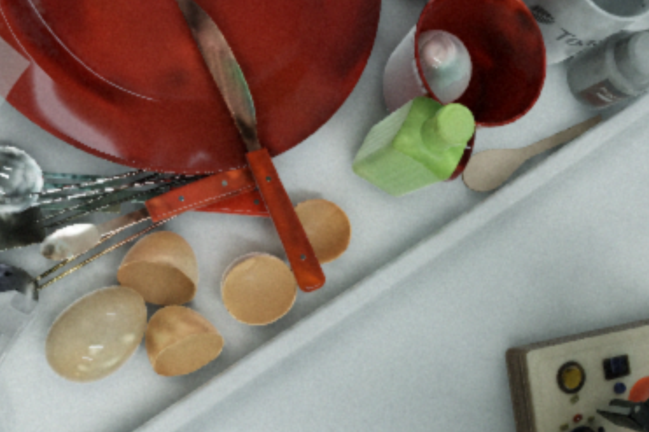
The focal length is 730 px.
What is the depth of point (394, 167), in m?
0.45
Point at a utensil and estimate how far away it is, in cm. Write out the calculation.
Position in the image: (228, 74)
Opposite edges: (193, 0), (316, 288)
Size in the image = √((316 − 193)² + (288 − 0)²) = 313 px
Physical size ≈ 19.4 cm
Depth = focal length × physical size / size in the image = 730 × 19.4 / 313 = 45.2 cm
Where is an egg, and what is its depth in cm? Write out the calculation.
Position in the image: (118, 315)
Opposite edges: (56, 375), (138, 293)
Size in the image = √((138 − 56)² + (375 − 293)²) = 116 px
Physical size ≈ 6.2 cm
Depth = focal length × physical size / size in the image = 730 × 6.2 / 116 = 39.0 cm
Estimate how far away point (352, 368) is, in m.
0.49
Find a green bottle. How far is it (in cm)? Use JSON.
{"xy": [399, 149], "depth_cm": 41.7}
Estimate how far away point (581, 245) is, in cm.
55.3
